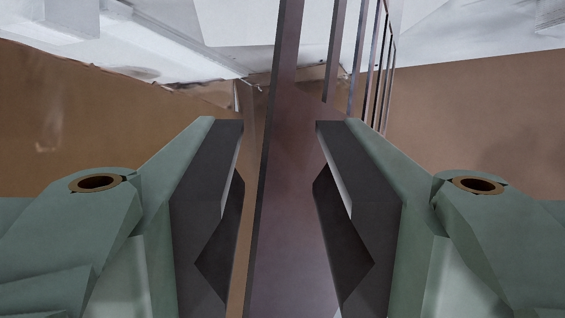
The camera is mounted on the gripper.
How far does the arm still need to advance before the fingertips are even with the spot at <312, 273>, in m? 0.021 metres
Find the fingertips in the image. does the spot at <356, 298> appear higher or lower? lower
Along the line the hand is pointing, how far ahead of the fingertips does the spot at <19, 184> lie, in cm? 18.0 centimetres
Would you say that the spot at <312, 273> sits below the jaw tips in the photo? yes
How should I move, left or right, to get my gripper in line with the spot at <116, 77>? left
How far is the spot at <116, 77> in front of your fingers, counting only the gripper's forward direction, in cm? 31.4 centimetres
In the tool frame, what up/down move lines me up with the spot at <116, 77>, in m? 0.020 metres down
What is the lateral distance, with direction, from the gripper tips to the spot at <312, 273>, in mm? 12 millimetres right
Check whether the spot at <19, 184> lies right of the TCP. no
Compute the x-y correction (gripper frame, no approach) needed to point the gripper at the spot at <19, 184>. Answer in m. 0.199 metres left, then 0.084 metres down
